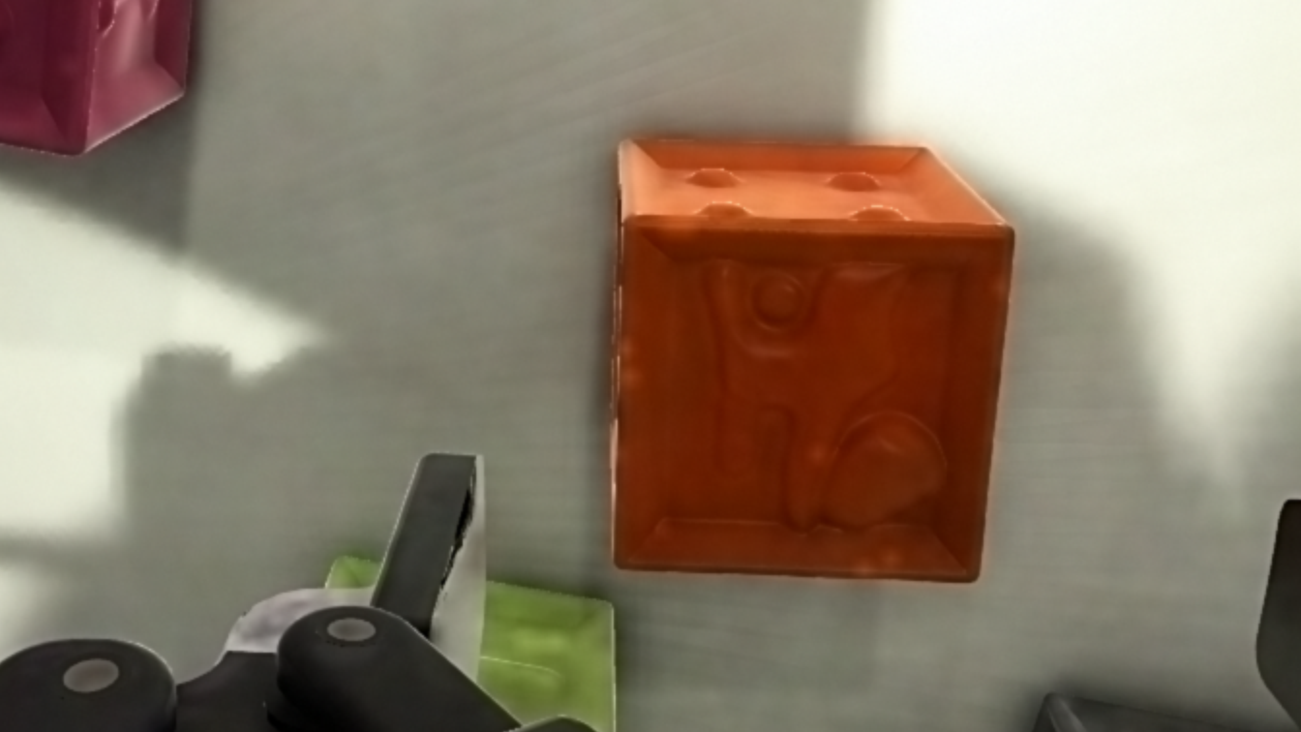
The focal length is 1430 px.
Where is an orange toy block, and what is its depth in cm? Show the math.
Location: (744, 316)
Edge pixels: (613, 355), (1002, 366)
Apparent size = √((1002 − 613)² + (366 − 355)²) = 389 px
Real size ≈ 5.4 cm
Depth = focal length × real size / apparent size = 1430 × 5.4 / 389 = 19.9 cm
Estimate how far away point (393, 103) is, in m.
0.25
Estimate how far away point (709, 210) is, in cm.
20.8
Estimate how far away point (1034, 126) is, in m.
0.24
